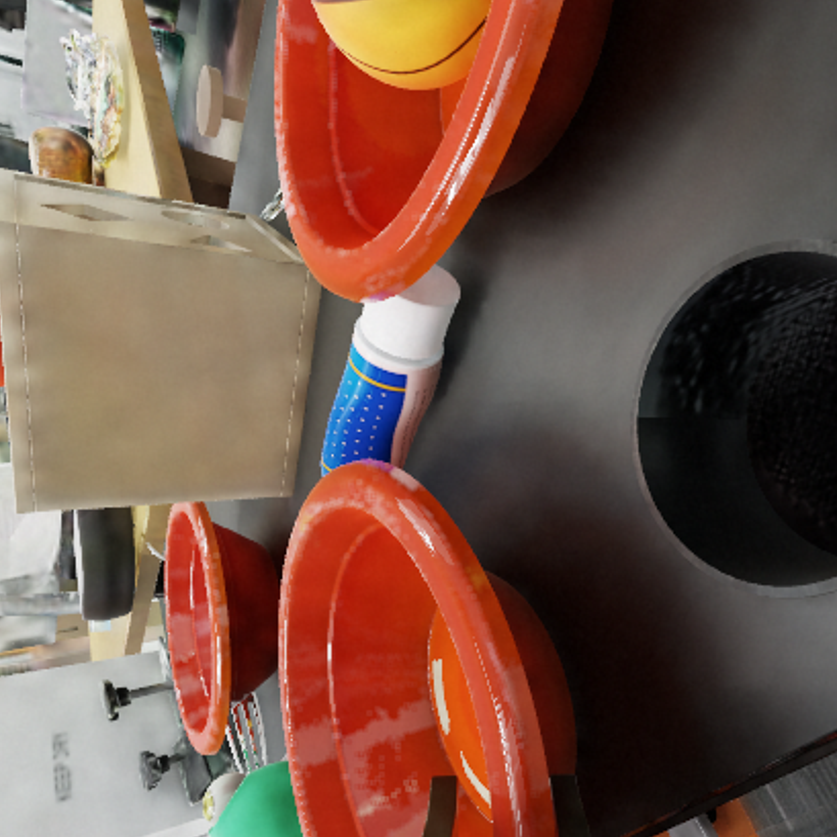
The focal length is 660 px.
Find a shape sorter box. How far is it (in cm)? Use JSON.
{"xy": [160, 312], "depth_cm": 31.8}
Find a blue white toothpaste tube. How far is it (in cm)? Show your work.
Pixel: (398, 402)
Edges: (335, 396), (421, 420)
Apparent span = sqrt((421 - 335)^2 + (420 - 396)^2) = 89 px
Real span ≈ 3.5 cm
Depth = focal length * real span / apparent span = 660 * 3.5 / 89 = 26.0 cm
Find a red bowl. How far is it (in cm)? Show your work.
Pixel: (234, 600)
Edges: (223, 528), (223, 736)
Apparent span = 736 - 528 = 208 px
Real span ≈ 12.9 cm
Depth = focal length * real span / apparent span = 660 * 12.9 / 208 = 40.9 cm
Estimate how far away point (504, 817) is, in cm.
14.5
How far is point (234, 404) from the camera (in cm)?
36.0
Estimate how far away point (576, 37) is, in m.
0.164
